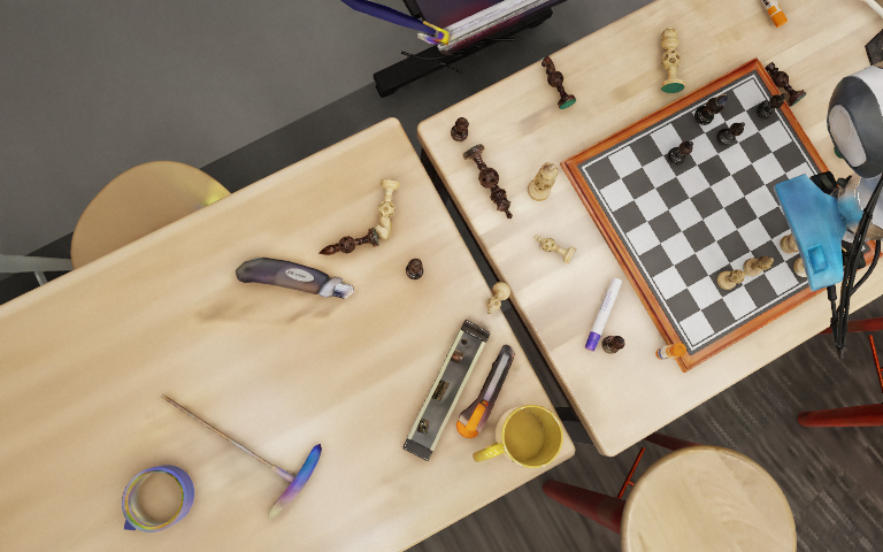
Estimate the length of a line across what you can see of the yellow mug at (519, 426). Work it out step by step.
Actual span ≈ 7.8 cm
Opposite edges: (516, 463), (522, 406)
Apparent span = √((522 - 516)² + (463 - 406)²) = 57 px
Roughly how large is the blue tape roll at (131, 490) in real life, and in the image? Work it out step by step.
Actual span ≈ 9.7 cm
Opposite edges: (121, 498), (194, 498)
Apparent span = 194 - 121 = 73 px
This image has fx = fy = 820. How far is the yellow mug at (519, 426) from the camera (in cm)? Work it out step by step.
Distance = focal length × actual span / apparent span = 820 × 7.8 / 57 = 112.2 cm
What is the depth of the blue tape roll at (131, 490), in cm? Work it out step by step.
Distance = focal length × actual span / apparent span = 820 × 9.7 / 73 = 109.0 cm
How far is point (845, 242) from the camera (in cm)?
100.8
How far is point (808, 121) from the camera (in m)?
1.336
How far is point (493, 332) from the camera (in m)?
1.246
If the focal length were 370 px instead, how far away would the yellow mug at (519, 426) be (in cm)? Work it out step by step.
Distance = focal length × actual span / apparent span = 370 × 7.8 / 57 = 50.6 cm
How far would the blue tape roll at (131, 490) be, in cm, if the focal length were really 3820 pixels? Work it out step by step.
Distance = focal length × actual span / apparent span = 3820 × 9.7 / 73 = 507.6 cm
